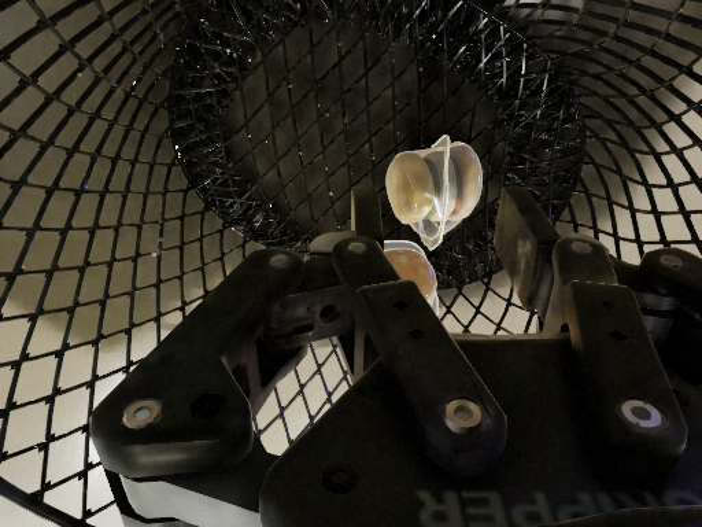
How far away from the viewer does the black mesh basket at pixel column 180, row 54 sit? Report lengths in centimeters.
16.6 cm
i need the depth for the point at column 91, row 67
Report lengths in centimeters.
11.9 cm
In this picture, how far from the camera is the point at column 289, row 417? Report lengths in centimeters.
26.7 cm
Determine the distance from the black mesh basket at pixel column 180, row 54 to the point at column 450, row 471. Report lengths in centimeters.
15.0 cm
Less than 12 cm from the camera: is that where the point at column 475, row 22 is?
no
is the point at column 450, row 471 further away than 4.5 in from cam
no
